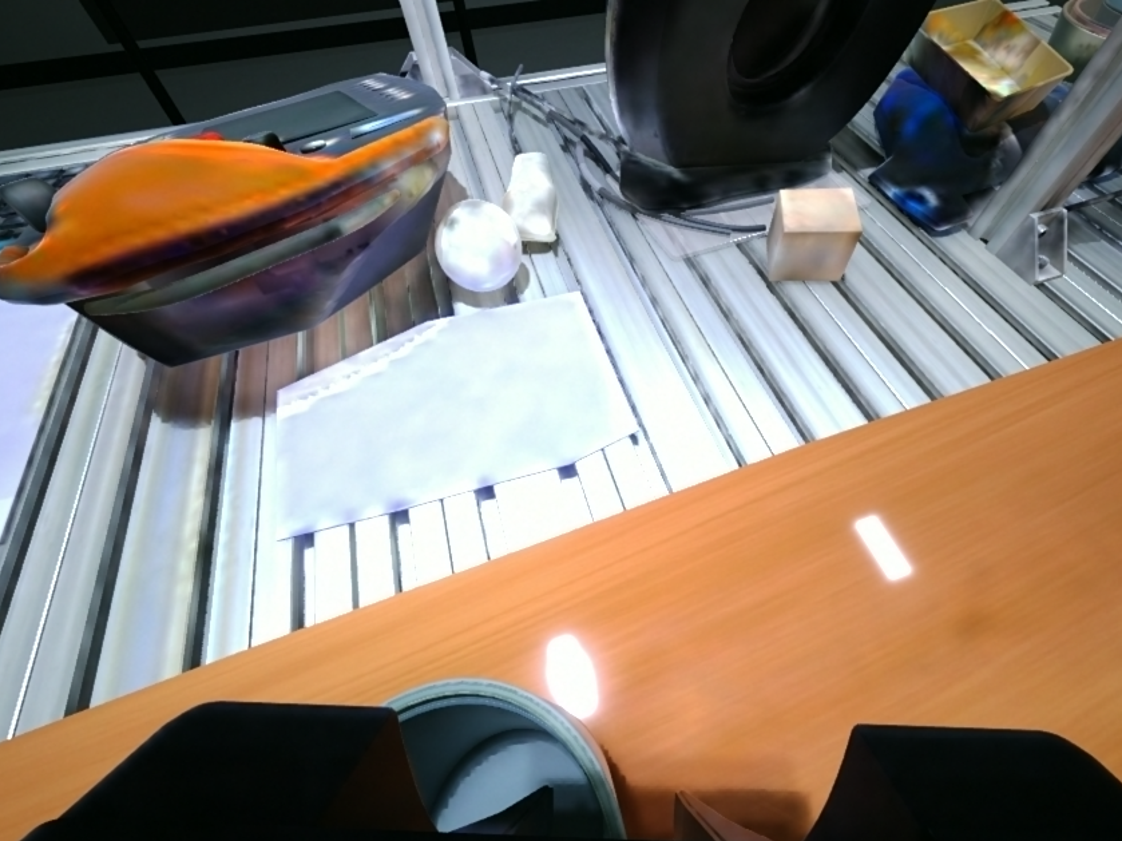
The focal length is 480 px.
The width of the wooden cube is 6.4 centimeters.
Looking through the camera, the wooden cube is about 30.7 centimeters away.
